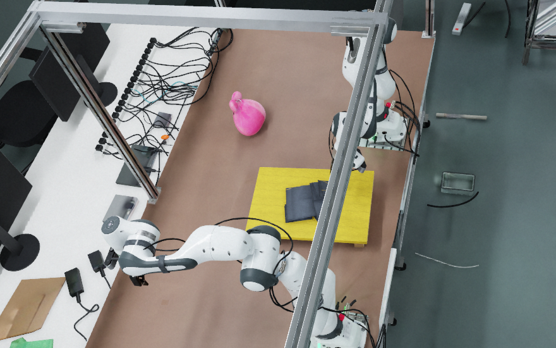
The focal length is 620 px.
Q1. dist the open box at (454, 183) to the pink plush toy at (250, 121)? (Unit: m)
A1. 1.34

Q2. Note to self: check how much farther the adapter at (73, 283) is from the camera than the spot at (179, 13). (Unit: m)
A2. 0.87

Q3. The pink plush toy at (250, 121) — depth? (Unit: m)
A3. 3.04

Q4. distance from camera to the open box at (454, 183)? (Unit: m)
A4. 3.59

